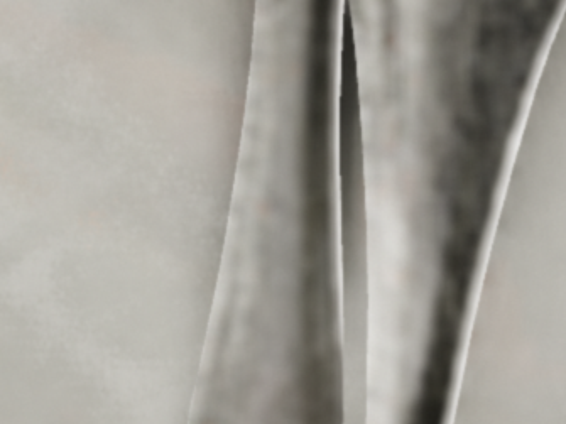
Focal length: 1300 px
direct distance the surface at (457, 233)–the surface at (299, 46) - 1 inch
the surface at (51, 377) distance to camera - 6 inches
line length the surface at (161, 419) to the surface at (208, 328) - 1 inch
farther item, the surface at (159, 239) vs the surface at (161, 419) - the surface at (161, 419)
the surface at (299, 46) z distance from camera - 4 inches
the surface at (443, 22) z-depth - 3 inches
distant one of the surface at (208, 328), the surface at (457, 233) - the surface at (208, 328)
